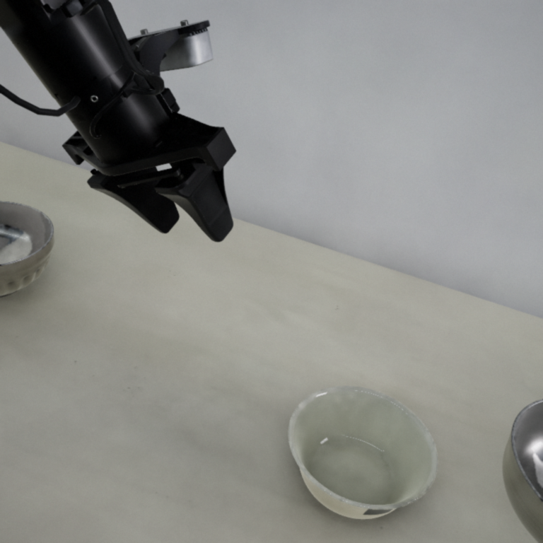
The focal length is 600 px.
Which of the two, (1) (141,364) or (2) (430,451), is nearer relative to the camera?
(2) (430,451)

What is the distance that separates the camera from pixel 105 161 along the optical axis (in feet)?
1.34

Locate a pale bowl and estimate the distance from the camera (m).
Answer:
[353, 429], 0.567 m

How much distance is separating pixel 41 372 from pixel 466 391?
446 millimetres

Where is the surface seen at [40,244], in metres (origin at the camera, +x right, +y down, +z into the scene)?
(-0.274, -0.031, 0.716)

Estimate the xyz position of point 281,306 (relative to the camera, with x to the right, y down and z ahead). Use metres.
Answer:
(0.013, 0.043, 0.737)

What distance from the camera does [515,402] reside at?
65.5 centimetres

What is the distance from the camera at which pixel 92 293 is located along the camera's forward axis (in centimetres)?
70.7

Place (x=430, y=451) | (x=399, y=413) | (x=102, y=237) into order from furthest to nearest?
1. (x=102, y=237)
2. (x=399, y=413)
3. (x=430, y=451)

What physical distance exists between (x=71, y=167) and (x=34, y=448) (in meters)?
0.55

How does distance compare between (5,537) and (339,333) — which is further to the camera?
(339,333)

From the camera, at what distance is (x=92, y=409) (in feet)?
1.86

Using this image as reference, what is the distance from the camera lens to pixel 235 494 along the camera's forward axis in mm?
515

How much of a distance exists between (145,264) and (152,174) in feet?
1.25

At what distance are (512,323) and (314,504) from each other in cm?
39.9

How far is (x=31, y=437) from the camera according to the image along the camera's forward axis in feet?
1.75

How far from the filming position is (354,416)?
1.851 ft

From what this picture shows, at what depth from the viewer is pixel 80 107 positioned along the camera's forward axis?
37.8 centimetres
